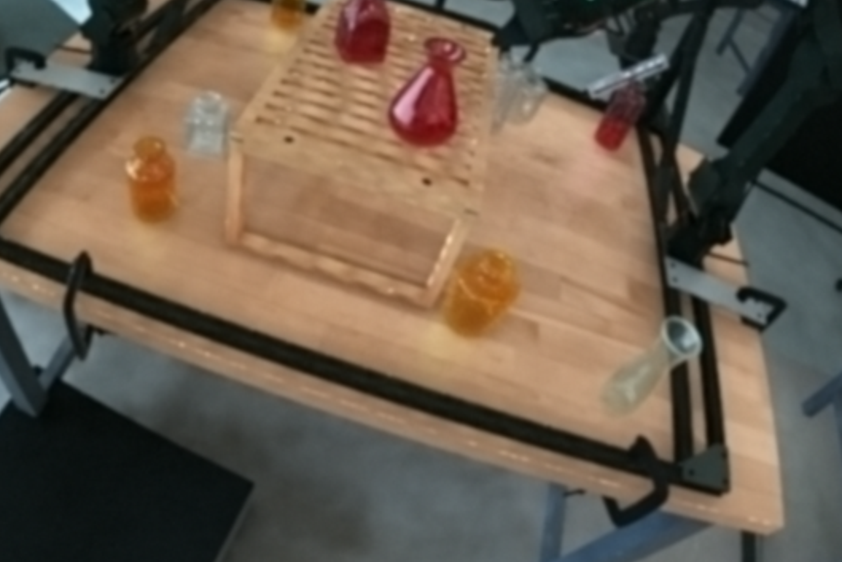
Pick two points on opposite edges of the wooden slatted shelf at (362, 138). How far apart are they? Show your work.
Physical size ≈ 25.0 cm
Endpoints: (250, 103), (485, 178)
Apparent size = √((485 - 250)² + (178 - 103)²) = 247 px
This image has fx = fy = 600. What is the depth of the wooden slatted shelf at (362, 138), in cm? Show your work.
Distance = focal length · physical size / apparent size = 600 · 25.0 / 247 = 60.7 cm
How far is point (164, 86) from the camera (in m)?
0.861
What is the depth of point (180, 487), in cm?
106.9
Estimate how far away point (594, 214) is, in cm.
85.0
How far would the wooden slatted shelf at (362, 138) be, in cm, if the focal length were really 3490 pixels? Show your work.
Distance = focal length · physical size / apparent size = 3490 · 25.0 / 247 = 353.2 cm
